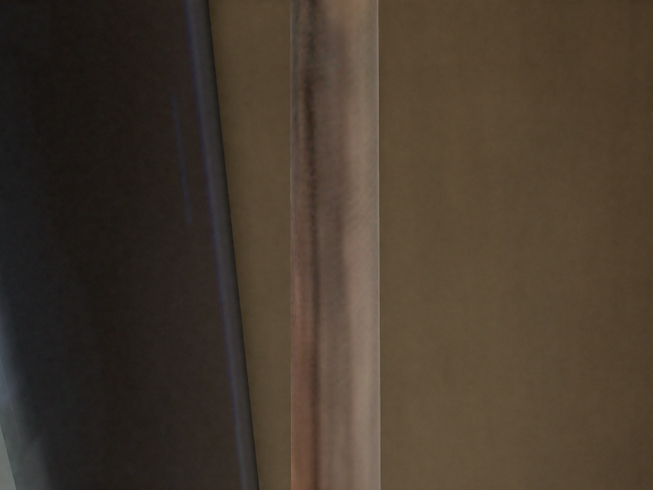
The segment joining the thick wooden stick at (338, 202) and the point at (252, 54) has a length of 0.104 metres.
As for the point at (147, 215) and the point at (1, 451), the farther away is the point at (147, 215).
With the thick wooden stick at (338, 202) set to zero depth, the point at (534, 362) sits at 0.118 metres.
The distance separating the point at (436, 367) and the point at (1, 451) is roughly 0.143 metres.
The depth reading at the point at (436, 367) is 0.204 metres.
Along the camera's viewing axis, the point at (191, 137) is 0.154 metres out.
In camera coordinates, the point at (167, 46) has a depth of 0.139 metres.
